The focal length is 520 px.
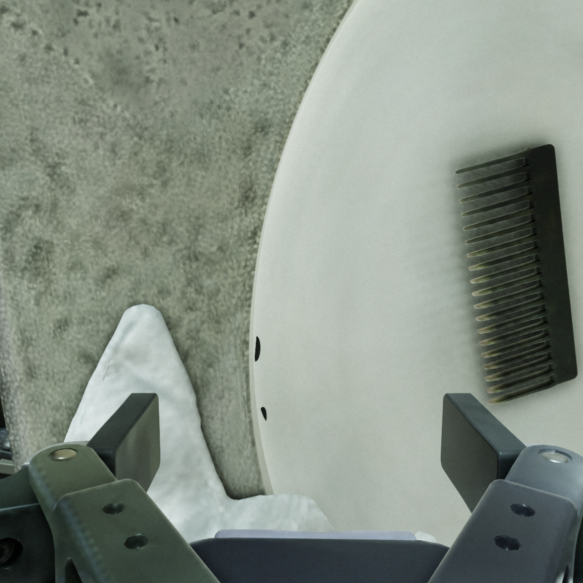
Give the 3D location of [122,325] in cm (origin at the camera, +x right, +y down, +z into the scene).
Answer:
(-6.3, 1.3, 19.3)

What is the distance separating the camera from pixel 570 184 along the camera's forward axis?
12.62 inches

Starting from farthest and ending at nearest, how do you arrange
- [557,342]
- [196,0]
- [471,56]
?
1. [557,342]
2. [471,56]
3. [196,0]

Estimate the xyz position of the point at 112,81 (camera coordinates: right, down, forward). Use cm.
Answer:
(-6.2, -7.3, 18.0)

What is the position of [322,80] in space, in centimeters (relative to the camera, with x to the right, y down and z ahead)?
(1.3, -9.0, 22.0)

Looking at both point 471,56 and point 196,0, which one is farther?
point 471,56

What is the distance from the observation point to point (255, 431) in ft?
0.698

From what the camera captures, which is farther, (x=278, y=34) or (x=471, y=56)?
(x=471, y=56)

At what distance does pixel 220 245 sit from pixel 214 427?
0.073 m

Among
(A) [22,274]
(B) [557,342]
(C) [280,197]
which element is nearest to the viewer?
(A) [22,274]

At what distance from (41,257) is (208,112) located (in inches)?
3.24

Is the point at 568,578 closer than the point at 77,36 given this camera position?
Yes

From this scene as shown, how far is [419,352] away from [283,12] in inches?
8.47

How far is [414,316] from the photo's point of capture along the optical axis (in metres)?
0.319

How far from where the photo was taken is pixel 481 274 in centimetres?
32.6

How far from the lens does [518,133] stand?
0.302m

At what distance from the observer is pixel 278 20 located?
6.88 inches

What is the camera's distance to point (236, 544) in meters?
0.074

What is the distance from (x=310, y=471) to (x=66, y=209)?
181 mm

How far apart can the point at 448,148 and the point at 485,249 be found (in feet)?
0.202

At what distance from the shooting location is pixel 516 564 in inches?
2.43

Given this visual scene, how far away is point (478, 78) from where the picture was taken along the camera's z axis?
279 millimetres

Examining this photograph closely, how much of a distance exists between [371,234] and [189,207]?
13.2 centimetres
